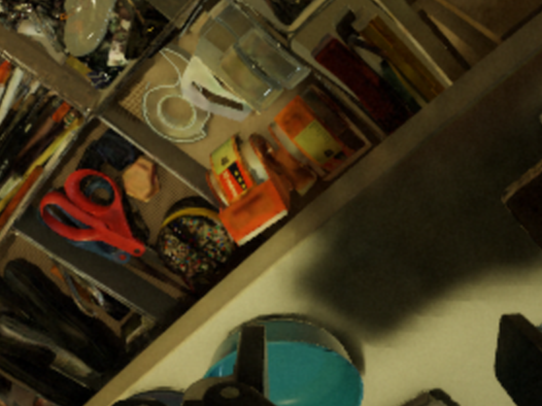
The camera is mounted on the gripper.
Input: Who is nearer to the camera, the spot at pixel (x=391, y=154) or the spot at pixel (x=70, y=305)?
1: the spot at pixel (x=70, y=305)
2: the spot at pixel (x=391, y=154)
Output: 2
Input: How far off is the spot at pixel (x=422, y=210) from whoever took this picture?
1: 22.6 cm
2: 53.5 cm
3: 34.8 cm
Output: 3
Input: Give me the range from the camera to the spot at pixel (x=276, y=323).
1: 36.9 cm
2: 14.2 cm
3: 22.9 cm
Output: 1
